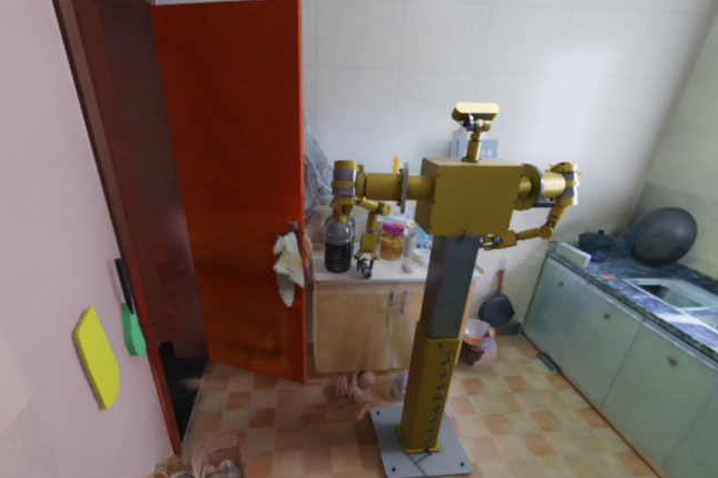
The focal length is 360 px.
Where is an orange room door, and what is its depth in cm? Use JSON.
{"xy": [231, 90], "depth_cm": 162.1}
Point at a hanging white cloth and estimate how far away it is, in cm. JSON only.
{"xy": [292, 267], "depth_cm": 183.2}
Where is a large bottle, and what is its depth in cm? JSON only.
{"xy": [333, 260], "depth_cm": 200.1}
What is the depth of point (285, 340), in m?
2.18
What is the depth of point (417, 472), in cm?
176.5
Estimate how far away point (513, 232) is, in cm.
191.9
